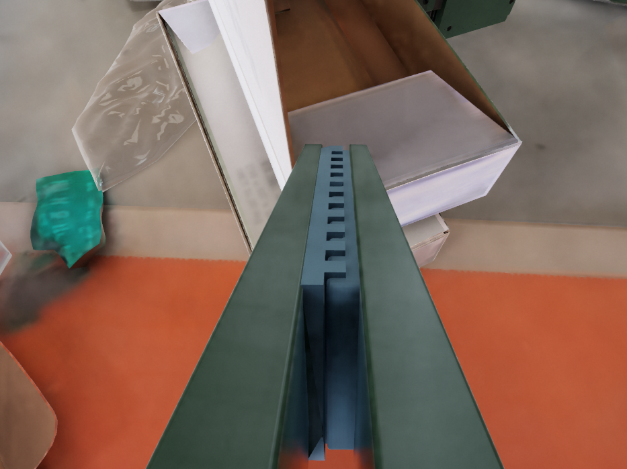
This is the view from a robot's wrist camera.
- What offset, measured in the gripper's frame, separates the fingertips from pixel (123, 389)? (in cm)
- Estimate: 12.7 cm to the left, 16.0 cm down and 9.3 cm forward.
- gripper has to go right for pixel (589, 98)? True or false?
- true
- how far do I still have to push forward to be even with pixel (589, 98)
(in cm)
- Around 28.4 cm forward.
- What's the remaining forward stroke to pixel (390, 149)? (in cm)
- 7.0 cm ahead.
- how far left-right is pixel (390, 149) relative to the hand
(in cm)
- From here, 2.0 cm to the right.
